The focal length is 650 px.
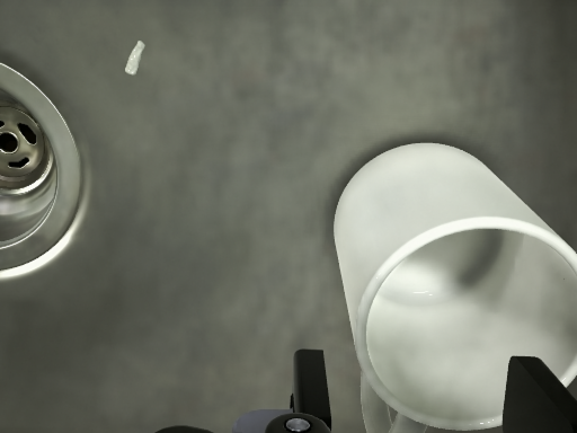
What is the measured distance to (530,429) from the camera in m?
0.145

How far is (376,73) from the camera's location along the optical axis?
0.295m

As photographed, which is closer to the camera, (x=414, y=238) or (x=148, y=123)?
(x=414, y=238)

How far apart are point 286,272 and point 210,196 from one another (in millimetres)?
55

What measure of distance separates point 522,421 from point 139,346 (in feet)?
0.788

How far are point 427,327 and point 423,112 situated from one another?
0.100 metres

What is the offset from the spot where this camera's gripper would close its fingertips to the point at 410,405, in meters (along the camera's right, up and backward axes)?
(0.013, -0.026, -0.072)

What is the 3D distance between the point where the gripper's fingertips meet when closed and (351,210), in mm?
125

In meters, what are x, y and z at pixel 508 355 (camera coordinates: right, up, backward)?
(0.089, -0.056, -0.262)

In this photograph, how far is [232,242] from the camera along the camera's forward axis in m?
0.328

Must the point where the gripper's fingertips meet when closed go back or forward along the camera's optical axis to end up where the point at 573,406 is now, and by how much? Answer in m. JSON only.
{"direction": "back", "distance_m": 0.032}

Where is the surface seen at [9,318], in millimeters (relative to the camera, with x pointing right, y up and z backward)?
(-148, -54, -343)

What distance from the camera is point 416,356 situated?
274 mm

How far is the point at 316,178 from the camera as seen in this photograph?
1.030 feet

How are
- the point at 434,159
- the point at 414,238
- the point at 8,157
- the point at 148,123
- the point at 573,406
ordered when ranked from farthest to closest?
1. the point at 8,157
2. the point at 148,123
3. the point at 434,159
4. the point at 414,238
5. the point at 573,406

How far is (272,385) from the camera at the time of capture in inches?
13.96

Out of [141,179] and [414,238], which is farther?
[141,179]

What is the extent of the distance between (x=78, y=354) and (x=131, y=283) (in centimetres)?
5.3

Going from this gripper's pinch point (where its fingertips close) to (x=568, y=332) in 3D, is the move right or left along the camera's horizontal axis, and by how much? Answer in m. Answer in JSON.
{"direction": "right", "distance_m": 0.071}

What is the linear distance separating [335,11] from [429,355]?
0.155m

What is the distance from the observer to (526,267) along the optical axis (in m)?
0.278

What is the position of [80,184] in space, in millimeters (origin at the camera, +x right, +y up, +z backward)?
(-103, 16, -320)

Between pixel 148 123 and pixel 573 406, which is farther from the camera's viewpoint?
pixel 148 123

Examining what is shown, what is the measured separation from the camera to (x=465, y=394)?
0.827 ft

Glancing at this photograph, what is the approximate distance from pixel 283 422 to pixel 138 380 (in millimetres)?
257

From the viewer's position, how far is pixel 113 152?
1.025 ft

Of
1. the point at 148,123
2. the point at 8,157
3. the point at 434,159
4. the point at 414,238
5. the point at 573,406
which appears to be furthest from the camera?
the point at 8,157
